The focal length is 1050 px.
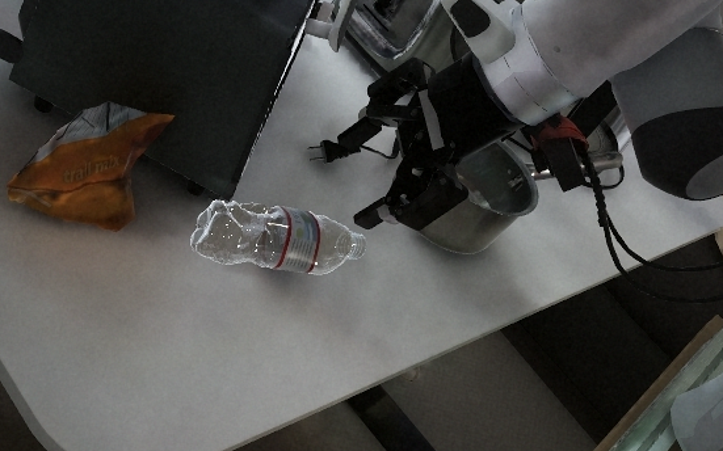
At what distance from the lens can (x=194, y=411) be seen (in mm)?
825

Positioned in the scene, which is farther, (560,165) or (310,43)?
(310,43)

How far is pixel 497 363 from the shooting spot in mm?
2300

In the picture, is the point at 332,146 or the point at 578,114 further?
the point at 578,114

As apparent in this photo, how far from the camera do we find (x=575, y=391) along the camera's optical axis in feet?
7.532

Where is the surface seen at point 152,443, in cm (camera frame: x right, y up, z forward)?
(-15.6, -16.4, 78.4)

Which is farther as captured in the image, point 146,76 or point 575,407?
point 575,407

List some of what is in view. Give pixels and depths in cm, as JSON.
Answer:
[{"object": "power cord", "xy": [327, 148], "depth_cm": 112.6}, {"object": "empty plastic bottle", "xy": [306, 234], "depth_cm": 96.3}, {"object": "orange snack bag", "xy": [68, 188], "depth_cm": 86.9}]

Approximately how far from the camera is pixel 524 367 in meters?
2.338

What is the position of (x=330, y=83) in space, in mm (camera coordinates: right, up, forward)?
(-38, 171, 1263)

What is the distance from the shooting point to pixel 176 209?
3.193 feet

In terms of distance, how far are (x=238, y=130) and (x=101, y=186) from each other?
0.423 ft

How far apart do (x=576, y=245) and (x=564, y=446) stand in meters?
1.041

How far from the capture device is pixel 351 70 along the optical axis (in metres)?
1.309

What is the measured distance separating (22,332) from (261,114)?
275 mm

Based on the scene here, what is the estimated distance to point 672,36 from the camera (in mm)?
767

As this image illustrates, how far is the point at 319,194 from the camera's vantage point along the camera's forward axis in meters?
1.100

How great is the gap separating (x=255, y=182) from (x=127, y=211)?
172 millimetres
